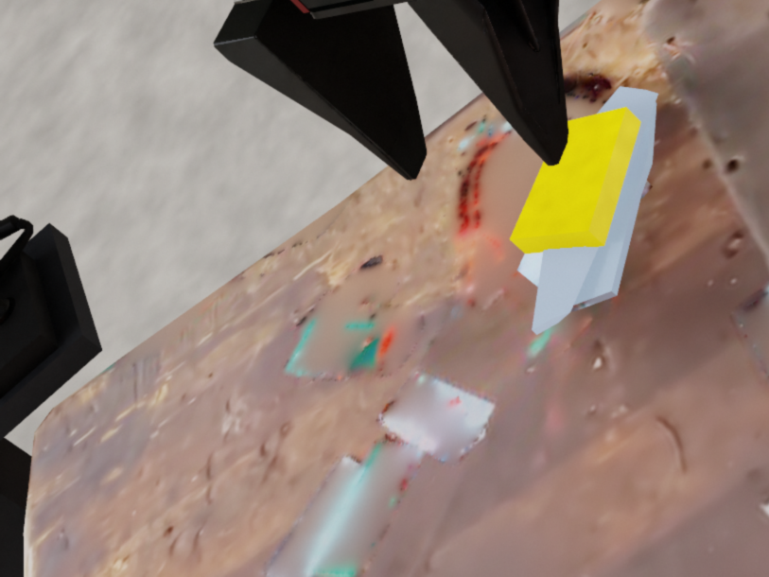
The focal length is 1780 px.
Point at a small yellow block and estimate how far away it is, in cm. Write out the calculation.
Pixel: (585, 181)
Edges: (554, 248), (613, 109)
Size in pixels = sqrt((613 - 554)^2 + (248 - 109)^2) = 151 px
Actual size: about 5.4 cm
Distance = focal length * actual size / size in pixels = 1780 * 5.4 / 151 = 63.7 cm
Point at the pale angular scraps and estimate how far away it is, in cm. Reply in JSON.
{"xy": [545, 268], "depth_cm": 60.0}
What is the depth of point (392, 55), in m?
0.588
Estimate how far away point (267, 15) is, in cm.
55.0
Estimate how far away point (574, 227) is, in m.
0.591
